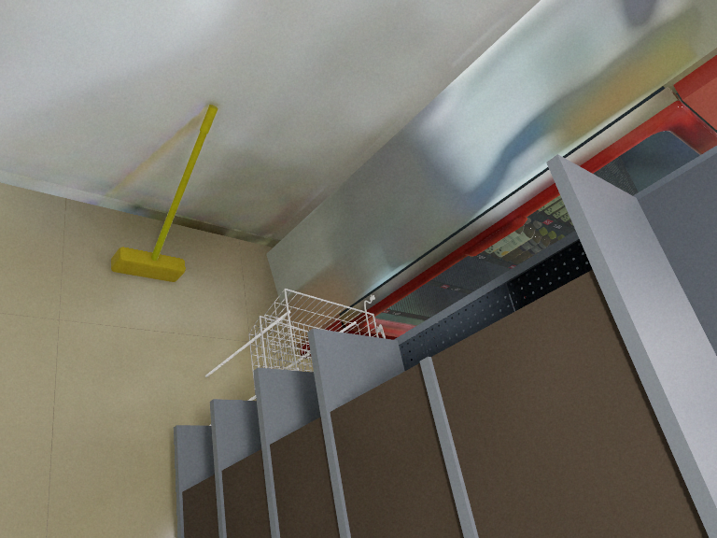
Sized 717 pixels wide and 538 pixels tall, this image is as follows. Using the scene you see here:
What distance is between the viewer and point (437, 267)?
7.304ft

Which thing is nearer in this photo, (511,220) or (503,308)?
(503,308)

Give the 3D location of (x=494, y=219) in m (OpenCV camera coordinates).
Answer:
(0.473, -0.174, 2.047)

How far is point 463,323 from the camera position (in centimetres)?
155.9

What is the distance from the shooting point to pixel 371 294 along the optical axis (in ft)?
8.019

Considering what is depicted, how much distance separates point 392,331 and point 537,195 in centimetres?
101.2

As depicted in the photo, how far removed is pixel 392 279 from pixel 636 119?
1.050 m

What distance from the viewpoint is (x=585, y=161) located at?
5.987 ft

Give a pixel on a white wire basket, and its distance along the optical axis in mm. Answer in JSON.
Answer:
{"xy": [284, 316], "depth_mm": 2053}

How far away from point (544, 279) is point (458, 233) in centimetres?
75.8

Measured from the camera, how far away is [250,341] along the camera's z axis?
219.4 centimetres

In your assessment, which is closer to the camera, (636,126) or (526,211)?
(636,126)

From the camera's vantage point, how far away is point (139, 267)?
2377 mm

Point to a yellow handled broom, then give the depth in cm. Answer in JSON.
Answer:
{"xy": [134, 260], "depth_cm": 234.5}

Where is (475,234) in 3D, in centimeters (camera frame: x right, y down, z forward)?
(42.0, -12.2, 210.6)

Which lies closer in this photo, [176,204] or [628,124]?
[628,124]

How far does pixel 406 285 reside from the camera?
91.87 inches

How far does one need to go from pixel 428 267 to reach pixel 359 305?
39.4cm

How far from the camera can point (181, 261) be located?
97.80 inches
